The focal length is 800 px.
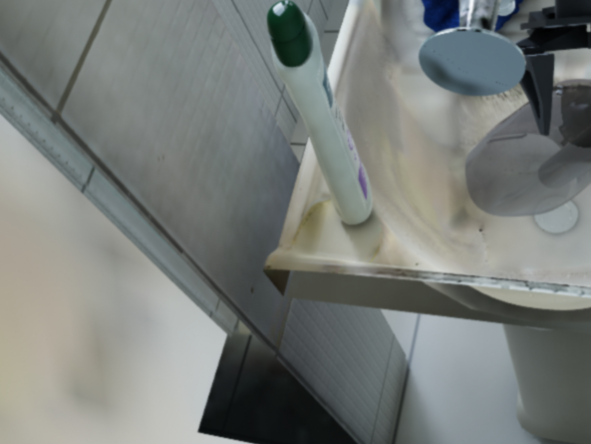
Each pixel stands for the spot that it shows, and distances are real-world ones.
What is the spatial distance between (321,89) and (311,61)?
32 millimetres

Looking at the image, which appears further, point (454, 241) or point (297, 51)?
point (454, 241)

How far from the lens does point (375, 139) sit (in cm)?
94.7

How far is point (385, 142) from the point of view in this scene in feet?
3.16

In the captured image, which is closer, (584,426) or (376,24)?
(376,24)

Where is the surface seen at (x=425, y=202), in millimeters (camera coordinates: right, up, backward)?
(163, 25, -999)

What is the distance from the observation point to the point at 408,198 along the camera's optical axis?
964 mm

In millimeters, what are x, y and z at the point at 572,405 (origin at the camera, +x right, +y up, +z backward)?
(459, -303, -1314)

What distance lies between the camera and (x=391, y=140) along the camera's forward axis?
97.7 centimetres

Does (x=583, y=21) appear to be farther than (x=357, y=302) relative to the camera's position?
No

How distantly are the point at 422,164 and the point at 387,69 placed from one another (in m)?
0.13

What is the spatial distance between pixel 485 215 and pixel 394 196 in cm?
14.1

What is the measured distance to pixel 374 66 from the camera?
98.1 cm

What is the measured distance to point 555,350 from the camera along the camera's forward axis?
3.659 feet

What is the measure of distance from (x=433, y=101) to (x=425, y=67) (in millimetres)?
564

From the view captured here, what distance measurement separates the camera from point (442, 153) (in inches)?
41.51

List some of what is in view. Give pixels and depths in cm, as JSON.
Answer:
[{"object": "chrome tap", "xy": [473, 45], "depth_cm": 43.1}, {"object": "white bottle", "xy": [291, 43], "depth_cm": 62.4}]

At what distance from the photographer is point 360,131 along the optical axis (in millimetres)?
928
